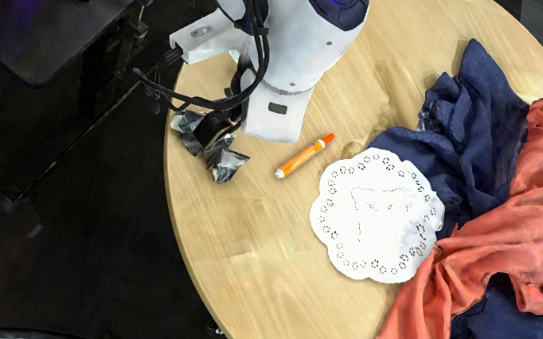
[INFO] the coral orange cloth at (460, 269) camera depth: 40.0 in
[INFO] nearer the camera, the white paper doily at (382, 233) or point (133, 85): the white paper doily at (382, 233)
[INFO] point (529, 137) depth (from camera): 43.1 in
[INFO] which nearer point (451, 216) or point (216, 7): point (451, 216)
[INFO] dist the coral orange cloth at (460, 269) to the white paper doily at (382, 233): 5.9 in
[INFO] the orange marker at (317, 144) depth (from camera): 39.7 in
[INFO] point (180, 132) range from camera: 37.3 in
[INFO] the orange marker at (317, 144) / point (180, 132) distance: 9.0 in
